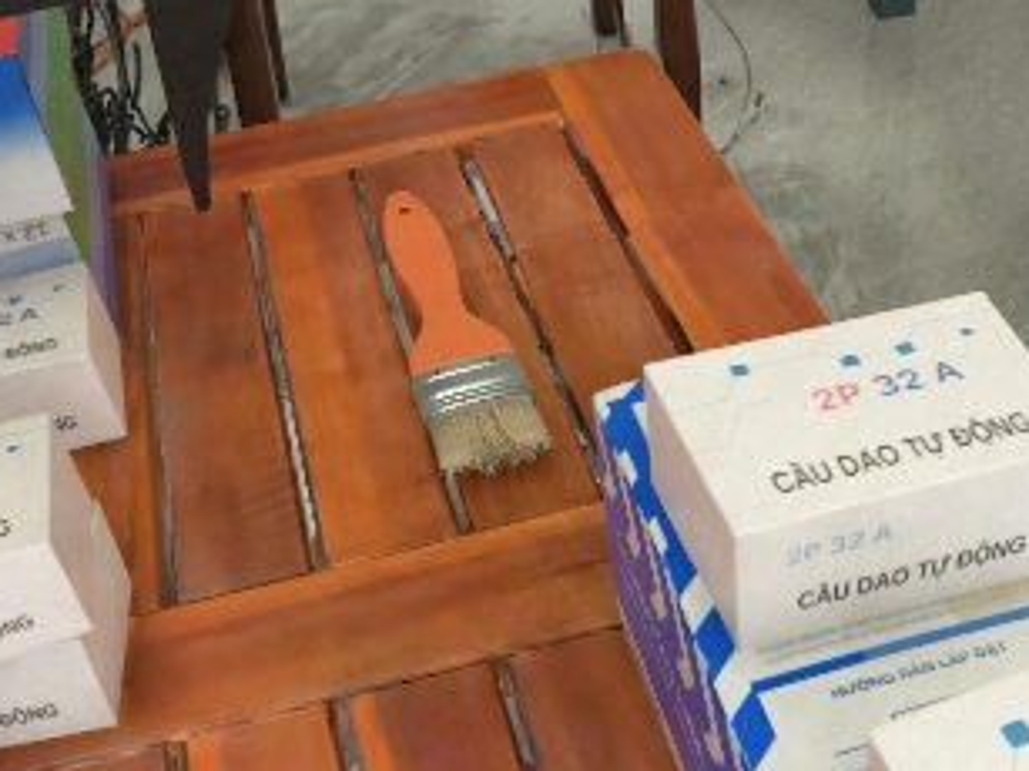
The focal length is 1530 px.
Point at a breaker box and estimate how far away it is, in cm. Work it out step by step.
Position in the image: (765, 450)
Edges: (838, 322), (910, 606)
Apparent size = √((910 - 838)² + (606 - 322)²) = 293 px
Physical size ≈ 6.1 cm
Depth = focal length × physical size / apparent size = 1530 × 6.1 / 293 = 31.9 cm
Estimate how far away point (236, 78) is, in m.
1.25
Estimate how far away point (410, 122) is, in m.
0.64
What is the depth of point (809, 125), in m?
1.57
